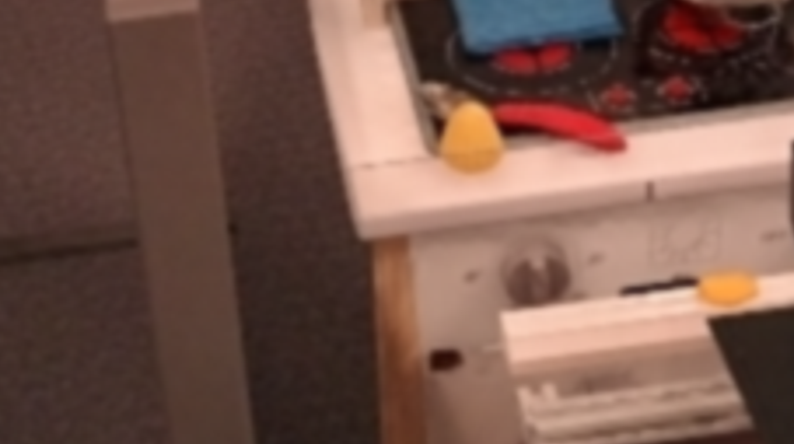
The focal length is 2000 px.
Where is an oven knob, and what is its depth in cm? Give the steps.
Position in the image: (522, 270)
Endpoints: (500, 274), (569, 274)
Size in the image = 569 − 500 = 69 px
Actual size ≈ 4.1 cm
Distance = focal length × actual size / size in the image = 2000 × 4.1 / 69 = 118.8 cm
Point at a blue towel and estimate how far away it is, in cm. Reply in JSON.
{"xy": [543, 5], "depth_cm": 131.8}
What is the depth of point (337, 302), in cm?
209.7
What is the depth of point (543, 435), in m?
0.984
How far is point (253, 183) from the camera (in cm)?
229.9
